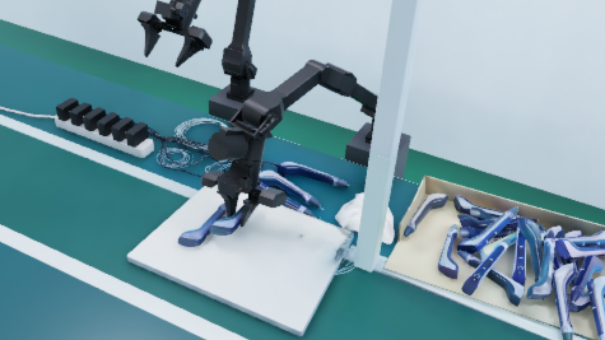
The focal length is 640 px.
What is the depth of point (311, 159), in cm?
172.8
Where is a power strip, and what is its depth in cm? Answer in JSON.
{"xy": [71, 120], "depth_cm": 174.6}
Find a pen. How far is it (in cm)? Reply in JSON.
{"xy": [424, 208], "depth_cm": 154.8}
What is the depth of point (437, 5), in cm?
270.6
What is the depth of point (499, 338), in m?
1.28
